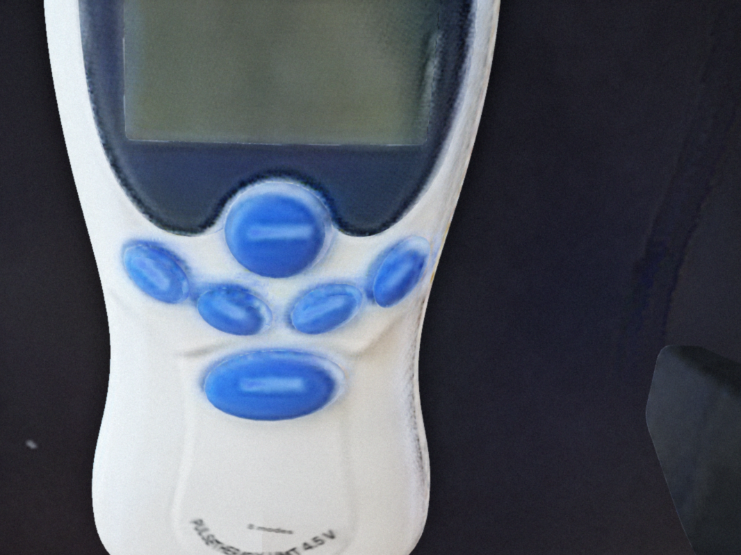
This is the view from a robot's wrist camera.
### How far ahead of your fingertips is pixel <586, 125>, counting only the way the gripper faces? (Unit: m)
About 0.068 meters, forward only.

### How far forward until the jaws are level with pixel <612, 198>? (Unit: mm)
69 millimeters or so.

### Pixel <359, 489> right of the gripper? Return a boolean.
True

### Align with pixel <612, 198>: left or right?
From what I can see, right.

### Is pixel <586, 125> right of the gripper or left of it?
I'm going with right.

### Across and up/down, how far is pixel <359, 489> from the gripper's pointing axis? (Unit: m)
Move the gripper 0.010 meters right and 0.048 meters down.

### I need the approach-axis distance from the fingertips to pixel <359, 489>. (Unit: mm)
Something like 43 millimeters.

